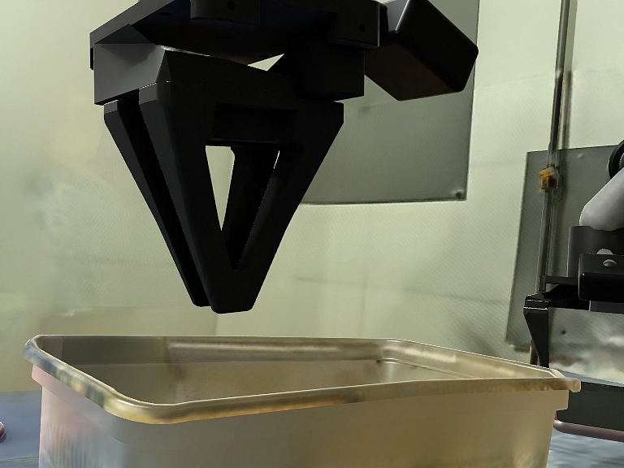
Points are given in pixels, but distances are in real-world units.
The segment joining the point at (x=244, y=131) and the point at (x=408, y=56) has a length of 3.3in.
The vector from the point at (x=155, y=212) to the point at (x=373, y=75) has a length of 4.6in.
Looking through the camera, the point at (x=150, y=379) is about 16.8in away.
